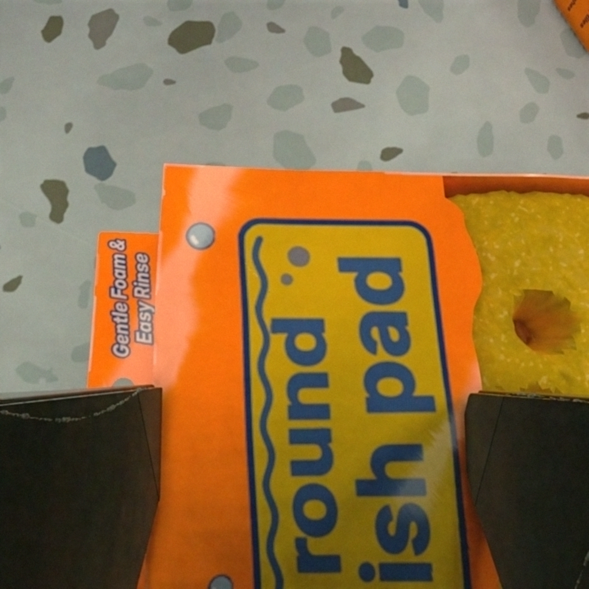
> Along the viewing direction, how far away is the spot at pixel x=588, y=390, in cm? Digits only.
12.8
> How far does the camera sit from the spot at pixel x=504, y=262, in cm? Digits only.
13.2
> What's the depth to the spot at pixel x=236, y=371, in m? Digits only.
0.120
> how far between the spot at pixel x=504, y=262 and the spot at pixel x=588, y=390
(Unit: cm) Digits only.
2.8
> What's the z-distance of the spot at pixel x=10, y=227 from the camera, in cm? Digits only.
26.2
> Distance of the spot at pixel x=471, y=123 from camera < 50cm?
yes
